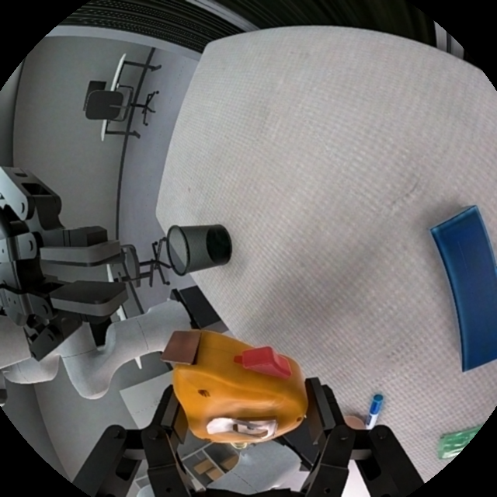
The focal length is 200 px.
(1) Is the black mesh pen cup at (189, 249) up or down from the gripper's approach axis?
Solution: up
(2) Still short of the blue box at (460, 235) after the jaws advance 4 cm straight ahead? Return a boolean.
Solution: false
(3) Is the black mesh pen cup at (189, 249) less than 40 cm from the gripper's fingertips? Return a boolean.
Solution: true
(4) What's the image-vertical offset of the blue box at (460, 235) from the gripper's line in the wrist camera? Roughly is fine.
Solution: 9 cm up
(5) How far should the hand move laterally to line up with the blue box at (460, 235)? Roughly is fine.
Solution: 18 cm right
